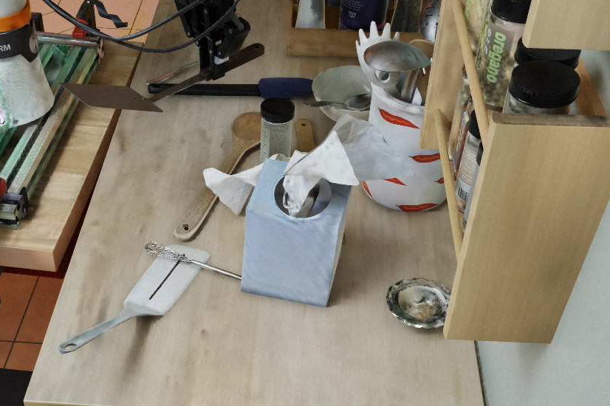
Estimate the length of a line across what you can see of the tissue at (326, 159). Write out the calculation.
Real span: about 12.2 cm
Endpoints: (284, 173), (386, 141)
Apparent span = sqrt((386 - 284)^2 + (173 - 141)^2) = 107 px
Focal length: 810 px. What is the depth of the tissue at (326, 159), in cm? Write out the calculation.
Depth = focal length * real span / apparent span = 810 * 12.2 / 107 = 92.4 cm
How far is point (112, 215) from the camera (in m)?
1.17
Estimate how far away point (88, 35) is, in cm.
149.3
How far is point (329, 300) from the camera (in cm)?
106.2
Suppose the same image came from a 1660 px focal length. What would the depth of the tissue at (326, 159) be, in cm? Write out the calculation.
Depth = focal length * real span / apparent span = 1660 * 12.2 / 107 = 189.3 cm
